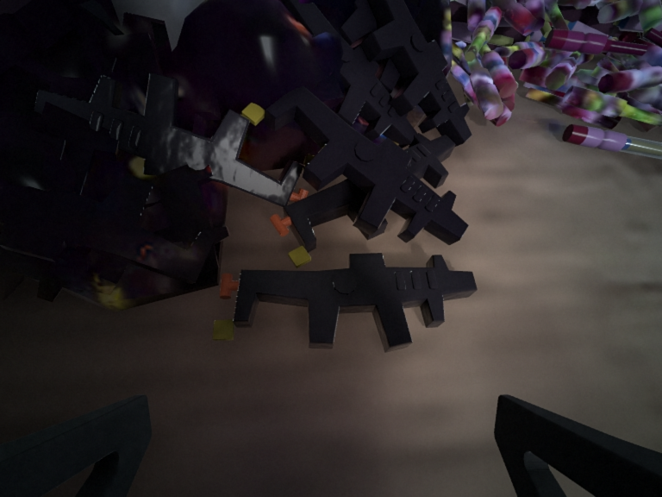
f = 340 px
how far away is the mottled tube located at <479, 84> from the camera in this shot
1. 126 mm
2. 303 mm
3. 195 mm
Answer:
3. 195 mm
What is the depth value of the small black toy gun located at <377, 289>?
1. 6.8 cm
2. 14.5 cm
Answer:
2. 14.5 cm
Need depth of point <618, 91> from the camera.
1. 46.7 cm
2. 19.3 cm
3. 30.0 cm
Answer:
2. 19.3 cm
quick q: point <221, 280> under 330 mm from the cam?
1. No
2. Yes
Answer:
2. Yes
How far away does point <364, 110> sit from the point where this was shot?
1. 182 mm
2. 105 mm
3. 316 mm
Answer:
1. 182 mm
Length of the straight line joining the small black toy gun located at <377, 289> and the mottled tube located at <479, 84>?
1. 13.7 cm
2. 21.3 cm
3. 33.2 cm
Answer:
1. 13.7 cm
